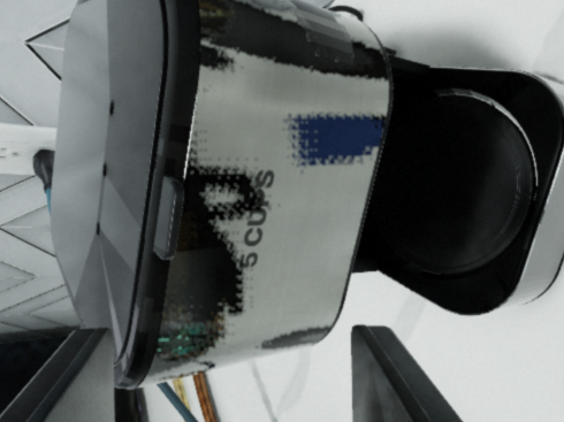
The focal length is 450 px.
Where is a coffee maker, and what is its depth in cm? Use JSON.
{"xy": [261, 122], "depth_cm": 12.8}
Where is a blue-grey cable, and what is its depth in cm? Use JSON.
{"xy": [164, 388], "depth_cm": 42.0}
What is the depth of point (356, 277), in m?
0.397
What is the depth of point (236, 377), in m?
0.560
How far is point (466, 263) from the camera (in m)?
0.265
